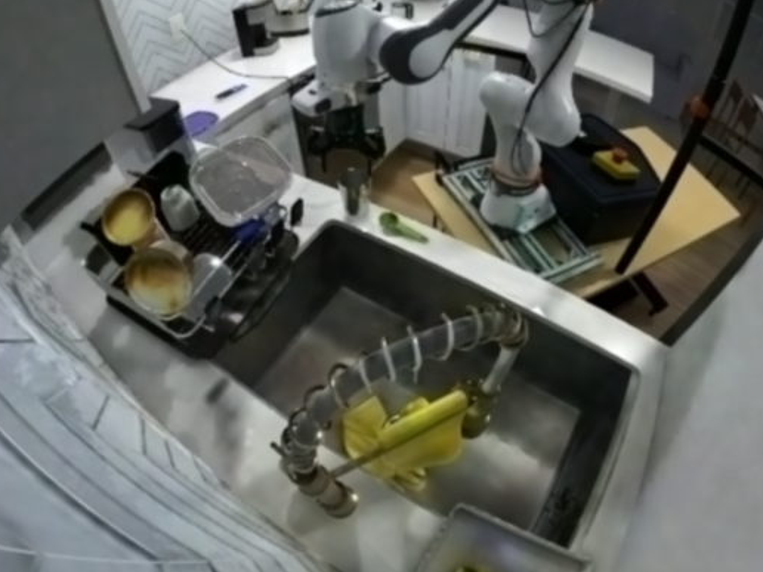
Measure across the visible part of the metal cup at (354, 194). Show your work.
Physical size ≈ 11.2 cm
Edges: (354, 168), (354, 220)
Size in pixels = 220 - 168 = 52 px
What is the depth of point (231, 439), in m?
0.59
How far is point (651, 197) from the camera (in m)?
0.86
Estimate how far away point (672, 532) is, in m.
0.35
